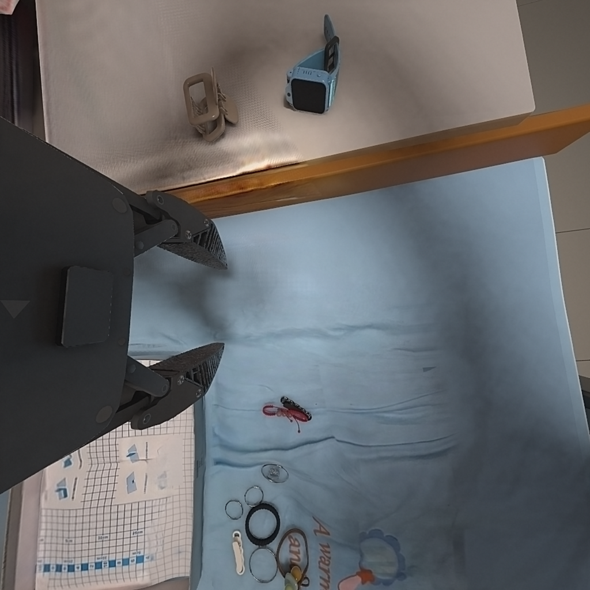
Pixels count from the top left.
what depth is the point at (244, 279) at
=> Maybe 27.1 cm.
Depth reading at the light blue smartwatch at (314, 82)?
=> The depth is 20.4 cm.
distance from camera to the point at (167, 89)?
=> 26.3 cm from the camera.
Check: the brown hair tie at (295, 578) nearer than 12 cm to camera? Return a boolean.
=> false
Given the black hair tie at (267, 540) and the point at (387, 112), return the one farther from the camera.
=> My answer is the black hair tie at (267, 540).
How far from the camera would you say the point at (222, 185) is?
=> I'd estimate 26.5 cm.
